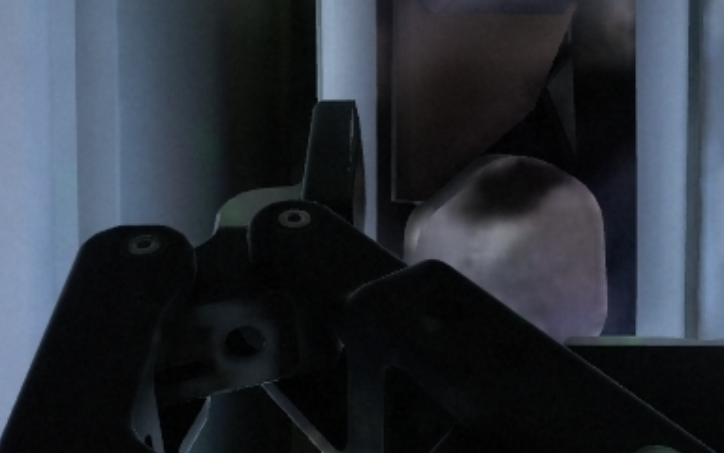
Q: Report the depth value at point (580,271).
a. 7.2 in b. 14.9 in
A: a. 7.2 in
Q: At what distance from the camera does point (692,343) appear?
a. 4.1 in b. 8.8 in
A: a. 4.1 in
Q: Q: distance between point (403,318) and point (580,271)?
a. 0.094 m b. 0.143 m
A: a. 0.094 m
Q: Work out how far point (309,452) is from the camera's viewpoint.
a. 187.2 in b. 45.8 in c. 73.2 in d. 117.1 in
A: b. 45.8 in
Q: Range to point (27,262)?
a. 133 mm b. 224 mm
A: b. 224 mm
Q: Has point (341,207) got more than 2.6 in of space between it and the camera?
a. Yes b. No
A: a. Yes
